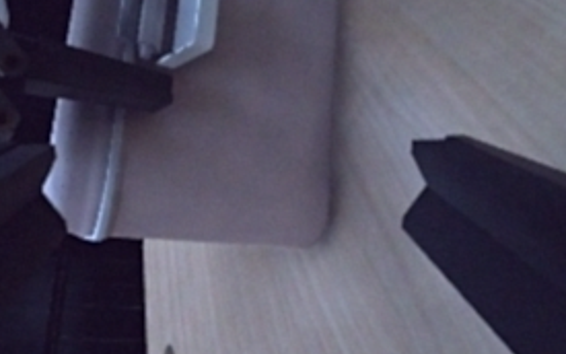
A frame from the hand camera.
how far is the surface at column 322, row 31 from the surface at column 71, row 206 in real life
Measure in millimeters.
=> Estimated: 176mm.
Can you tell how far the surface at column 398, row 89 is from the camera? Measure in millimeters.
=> Estimated at 217mm.
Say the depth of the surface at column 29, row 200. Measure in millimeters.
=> I'd estimate 83mm.
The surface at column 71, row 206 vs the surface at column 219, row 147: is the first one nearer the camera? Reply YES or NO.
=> YES
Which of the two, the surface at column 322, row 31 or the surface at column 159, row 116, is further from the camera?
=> The surface at column 322, row 31 is more distant.
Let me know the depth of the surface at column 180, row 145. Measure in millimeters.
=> Estimated at 202mm.
